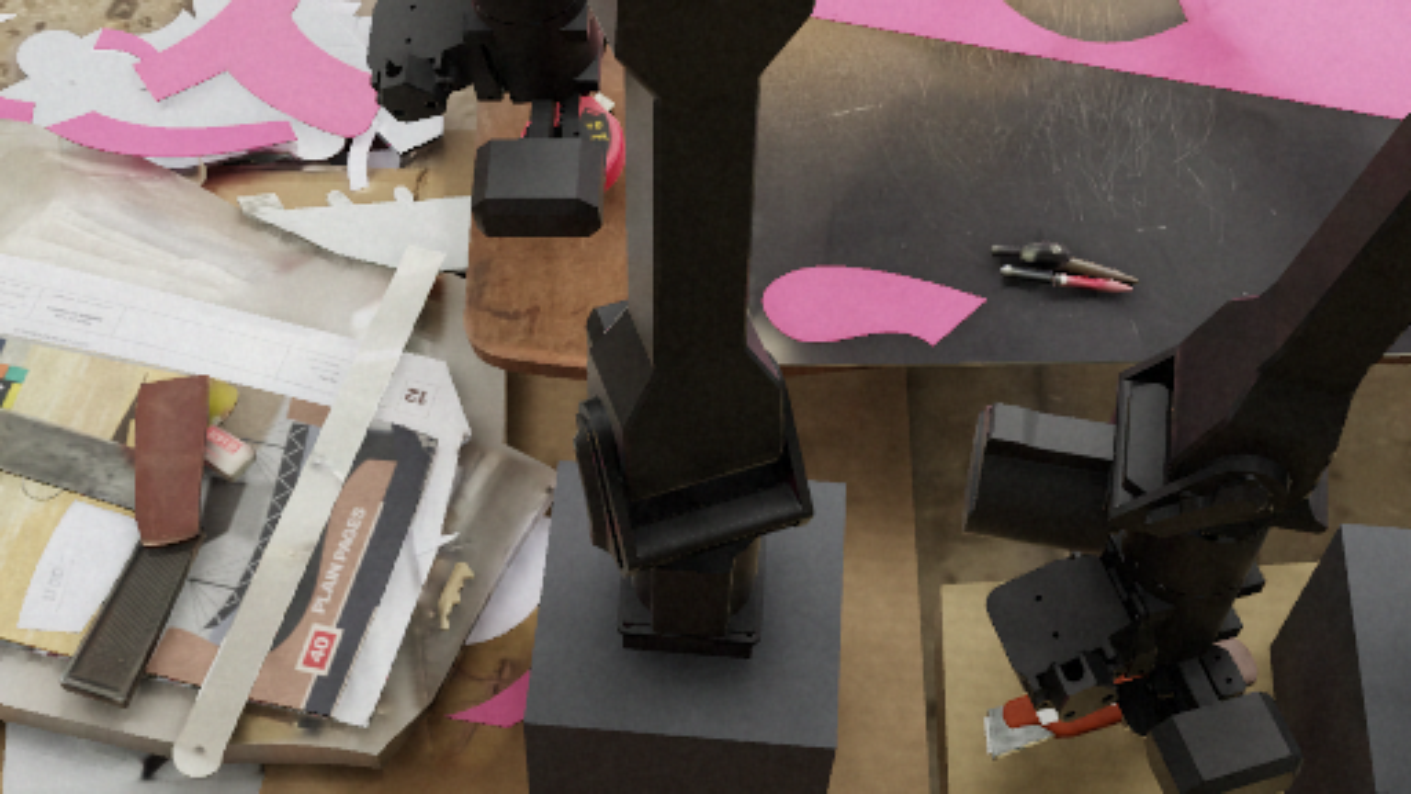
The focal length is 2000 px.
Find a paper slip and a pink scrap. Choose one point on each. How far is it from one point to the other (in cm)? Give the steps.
Paper slip: pixel (75, 566), depth ≈ 104.3 cm
Pink scrap: pixel (855, 290), depth ≈ 104.3 cm
Gap across the image ≈ 43.2 cm
Depth gap = 104.3 − 104.3 = 0.0 cm
Distance = √(gap across the image² + depth gap²) = √(43.2² + 0.0²) = 43.2 cm
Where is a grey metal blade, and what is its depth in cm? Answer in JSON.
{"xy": [70, 470], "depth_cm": 107.4}
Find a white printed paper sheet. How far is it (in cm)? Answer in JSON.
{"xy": [81, 296], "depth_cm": 114.7}
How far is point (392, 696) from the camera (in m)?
1.027
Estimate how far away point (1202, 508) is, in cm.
79.0
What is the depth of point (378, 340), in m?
1.133
